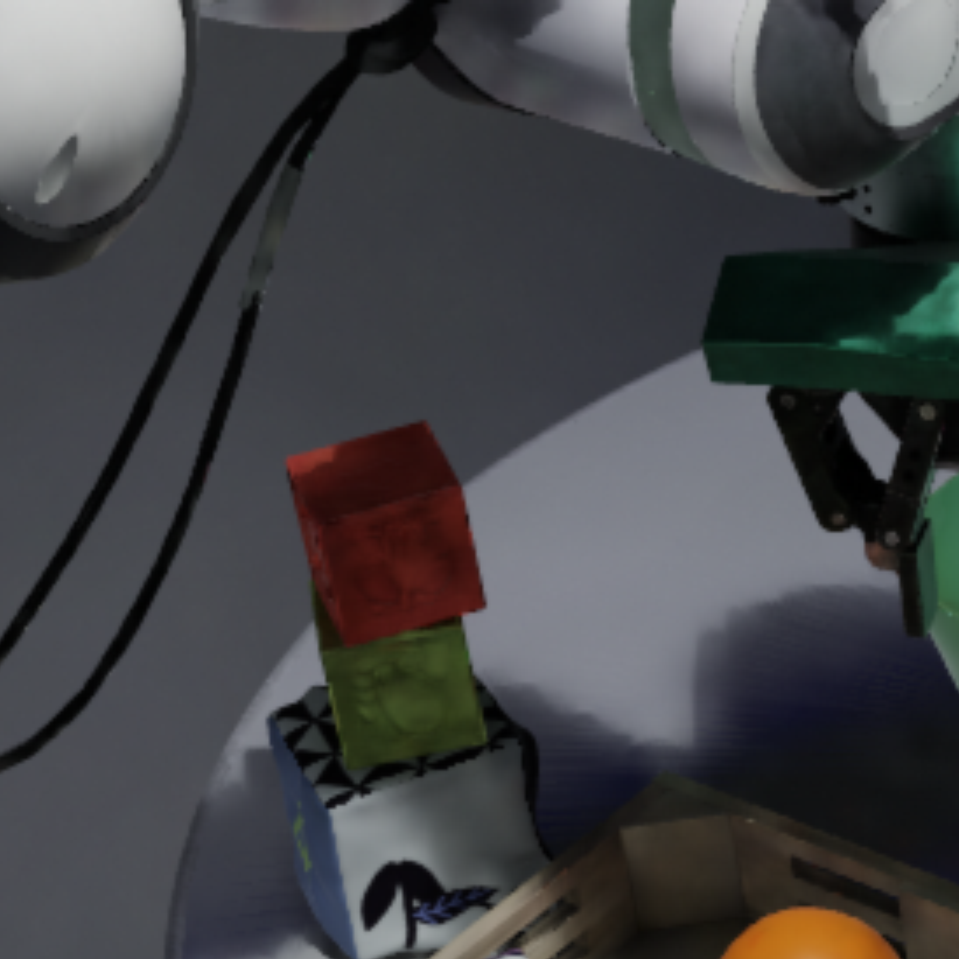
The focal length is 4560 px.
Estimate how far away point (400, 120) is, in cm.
235.0
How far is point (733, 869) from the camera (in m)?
1.706
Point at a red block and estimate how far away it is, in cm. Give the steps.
Pixel: (369, 505)
Edge pixels: (361, 438), (413, 629)
Apparent size = √((413 - 361)² + (629 - 438)²) = 198 px
Actual size ≈ 7.5 cm
Depth = focal length · actual size / apparent size = 4560 · 7.5 / 198 = 172.7 cm
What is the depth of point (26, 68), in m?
0.958
